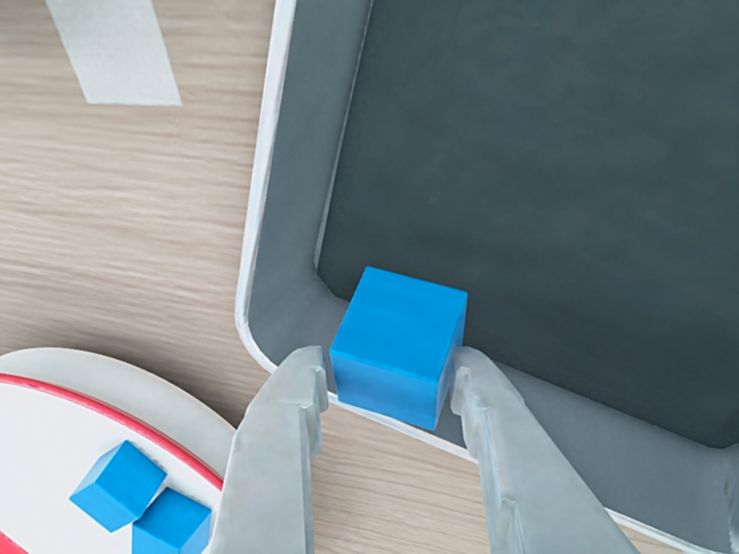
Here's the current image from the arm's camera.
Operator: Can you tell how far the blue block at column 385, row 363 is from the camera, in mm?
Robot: Maybe 130mm.
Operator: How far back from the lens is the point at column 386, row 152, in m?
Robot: 0.16m from the camera.
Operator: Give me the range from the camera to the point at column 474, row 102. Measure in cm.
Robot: That's 15cm.
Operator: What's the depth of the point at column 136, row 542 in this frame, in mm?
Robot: I'd estimate 265mm.
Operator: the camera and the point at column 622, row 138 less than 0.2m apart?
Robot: yes
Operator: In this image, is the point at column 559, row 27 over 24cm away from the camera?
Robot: no
